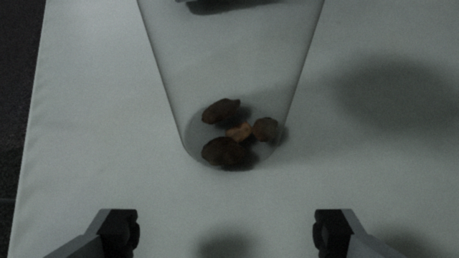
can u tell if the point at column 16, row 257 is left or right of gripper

Left.

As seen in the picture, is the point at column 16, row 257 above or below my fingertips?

Below.

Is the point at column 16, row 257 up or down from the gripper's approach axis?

Down.

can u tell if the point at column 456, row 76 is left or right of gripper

Right.

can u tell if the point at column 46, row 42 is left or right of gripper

Left.

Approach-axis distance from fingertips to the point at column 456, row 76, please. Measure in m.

0.158 m.

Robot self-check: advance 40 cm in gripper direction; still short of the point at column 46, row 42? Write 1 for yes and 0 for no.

0

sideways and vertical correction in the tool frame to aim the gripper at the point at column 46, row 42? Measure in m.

Left by 0.189 m; up by 0.052 m.

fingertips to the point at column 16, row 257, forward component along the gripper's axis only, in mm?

13 mm.

